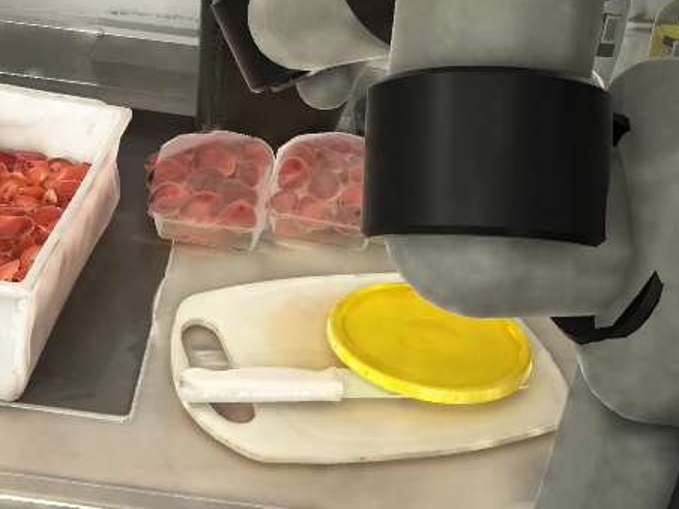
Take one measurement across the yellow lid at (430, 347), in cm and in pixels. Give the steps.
Actual size ≈ 16.3 cm
Edges: (330, 313), (525, 380)
Apparent size = √((525 − 330)² + (380 − 313)²) = 206 px
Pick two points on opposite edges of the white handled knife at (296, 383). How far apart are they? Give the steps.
Actual size ≈ 15.4 cm
Edges: (177, 385), (375, 383)
Apparent size = √((375 − 177)² + (385 − 383)²) = 198 px
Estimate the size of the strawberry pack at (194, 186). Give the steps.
Actual size ≈ 11.4 cm
Edges: (147, 183), (270, 193)
Apparent size = √((270 − 147)² + (193 − 183)²) = 123 px
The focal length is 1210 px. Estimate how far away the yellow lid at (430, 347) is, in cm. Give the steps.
Depth = focal length × actual size / apparent size = 1210 × 16.3 / 206 = 95.7 cm
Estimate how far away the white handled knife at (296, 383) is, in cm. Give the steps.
Depth = focal length × actual size / apparent size = 1210 × 15.4 / 198 = 94.1 cm
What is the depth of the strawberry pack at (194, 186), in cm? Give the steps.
Depth = focal length × actual size / apparent size = 1210 × 11.4 / 123 = 112.1 cm
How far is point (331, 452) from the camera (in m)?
0.860
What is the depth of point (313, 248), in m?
1.121
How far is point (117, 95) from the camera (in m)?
1.369
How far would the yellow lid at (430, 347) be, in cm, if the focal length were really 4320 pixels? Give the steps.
Depth = focal length × actual size / apparent size = 4320 × 16.3 / 206 = 341.8 cm
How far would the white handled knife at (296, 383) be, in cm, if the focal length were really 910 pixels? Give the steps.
Depth = focal length × actual size / apparent size = 910 × 15.4 / 198 = 70.8 cm
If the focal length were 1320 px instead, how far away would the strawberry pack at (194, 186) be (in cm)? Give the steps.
Depth = focal length × actual size / apparent size = 1320 × 11.4 / 123 = 122.3 cm
